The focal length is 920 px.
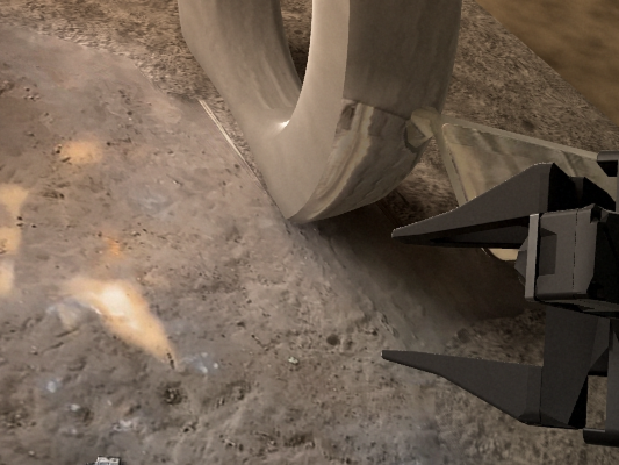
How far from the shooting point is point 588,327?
31.0 centimetres

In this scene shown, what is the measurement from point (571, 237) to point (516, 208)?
0.086 m

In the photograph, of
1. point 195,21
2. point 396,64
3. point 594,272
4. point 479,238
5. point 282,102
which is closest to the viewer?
point 594,272

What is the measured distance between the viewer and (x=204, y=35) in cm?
105.4

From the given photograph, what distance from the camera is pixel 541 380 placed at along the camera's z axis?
0.311 meters

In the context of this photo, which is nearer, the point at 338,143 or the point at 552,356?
the point at 552,356

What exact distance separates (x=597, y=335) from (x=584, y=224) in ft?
0.257

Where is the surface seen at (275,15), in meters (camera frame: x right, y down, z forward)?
(-0.039, -0.253, 1.074)

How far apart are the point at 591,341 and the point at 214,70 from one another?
0.792 meters

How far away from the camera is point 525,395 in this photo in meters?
0.313

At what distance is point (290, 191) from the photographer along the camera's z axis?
0.857m

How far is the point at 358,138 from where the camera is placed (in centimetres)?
75.2

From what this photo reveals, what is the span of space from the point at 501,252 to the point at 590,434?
0.466 metres

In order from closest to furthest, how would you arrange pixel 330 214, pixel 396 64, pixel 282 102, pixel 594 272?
pixel 594 272
pixel 396 64
pixel 330 214
pixel 282 102

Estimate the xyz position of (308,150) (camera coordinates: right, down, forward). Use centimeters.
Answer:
(-0.1, -7.1, 80.1)

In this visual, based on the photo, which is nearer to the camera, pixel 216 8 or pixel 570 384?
pixel 570 384

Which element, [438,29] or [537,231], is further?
[438,29]

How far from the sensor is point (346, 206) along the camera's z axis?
2.811ft

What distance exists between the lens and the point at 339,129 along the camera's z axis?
2.440 feet

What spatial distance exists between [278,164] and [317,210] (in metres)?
0.075

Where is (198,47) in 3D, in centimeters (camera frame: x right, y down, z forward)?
(-13.0, -21.6, 107.5)

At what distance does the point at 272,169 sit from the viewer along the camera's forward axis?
90.1 cm

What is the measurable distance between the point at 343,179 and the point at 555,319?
48.6cm
